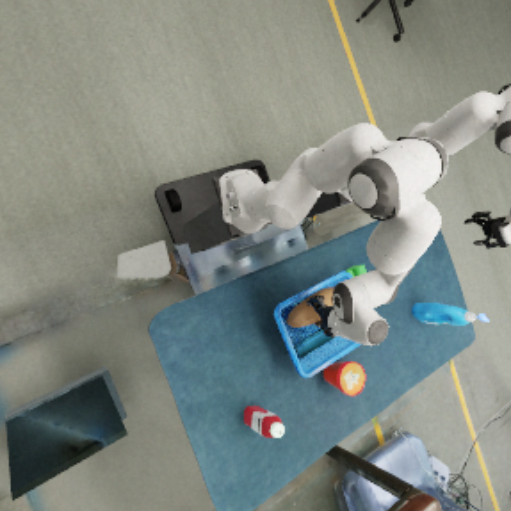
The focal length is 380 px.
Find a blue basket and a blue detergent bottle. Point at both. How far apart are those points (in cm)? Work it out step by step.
Blue basket: pixel (323, 358), depth ≈ 131.7 cm
Blue detergent bottle: pixel (431, 317), depth ≈ 157.7 cm
Offset in the image plane ≈ 50.6 cm
Depth offset = 157.7 − 131.7 = 26.0 cm
Straight-line distance = √(offset in the image plane² + depth offset²) = √(50.6² + 26.0²) = 56.9 cm
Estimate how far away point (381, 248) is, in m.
0.79
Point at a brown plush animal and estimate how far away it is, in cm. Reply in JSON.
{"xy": [303, 312], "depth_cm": 126.4}
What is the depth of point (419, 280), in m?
1.69
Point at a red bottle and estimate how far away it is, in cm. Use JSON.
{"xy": [262, 419], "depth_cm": 113.7}
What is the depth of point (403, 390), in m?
1.57
